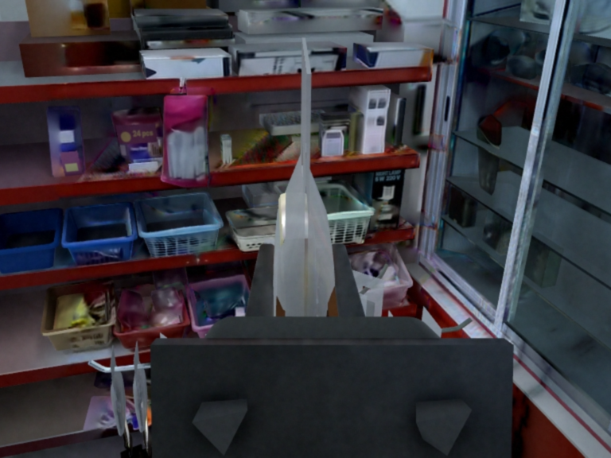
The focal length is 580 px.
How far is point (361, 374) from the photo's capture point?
43 mm

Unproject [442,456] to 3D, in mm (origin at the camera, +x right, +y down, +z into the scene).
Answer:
(10, 17, 44)

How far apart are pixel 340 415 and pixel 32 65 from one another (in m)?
2.04

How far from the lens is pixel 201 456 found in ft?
0.14

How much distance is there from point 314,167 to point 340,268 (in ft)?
6.39

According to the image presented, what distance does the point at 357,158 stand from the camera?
2115 mm

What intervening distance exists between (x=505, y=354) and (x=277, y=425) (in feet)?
0.06

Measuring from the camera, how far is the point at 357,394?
0.142 feet

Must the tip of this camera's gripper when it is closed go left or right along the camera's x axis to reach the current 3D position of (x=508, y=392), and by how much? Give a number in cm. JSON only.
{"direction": "right", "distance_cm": 1.6}

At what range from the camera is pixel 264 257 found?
5.57 inches

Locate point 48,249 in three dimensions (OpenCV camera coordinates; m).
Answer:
(-0.870, 0.069, 1.942)

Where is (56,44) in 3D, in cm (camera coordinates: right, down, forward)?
(-78.6, -58.3, 181.2)

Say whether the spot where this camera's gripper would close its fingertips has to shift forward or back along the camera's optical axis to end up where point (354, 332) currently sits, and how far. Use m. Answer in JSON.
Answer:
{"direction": "back", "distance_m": 0.101}

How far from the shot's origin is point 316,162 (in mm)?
2069

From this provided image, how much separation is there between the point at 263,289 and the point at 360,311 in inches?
0.88

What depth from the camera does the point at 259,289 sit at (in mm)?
129

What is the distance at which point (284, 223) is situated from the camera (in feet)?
0.45

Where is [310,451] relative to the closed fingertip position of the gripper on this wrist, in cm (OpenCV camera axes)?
(0.1, 0.1, -11.1)

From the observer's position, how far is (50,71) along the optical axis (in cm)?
183.7

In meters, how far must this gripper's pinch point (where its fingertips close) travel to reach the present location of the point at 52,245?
1.97
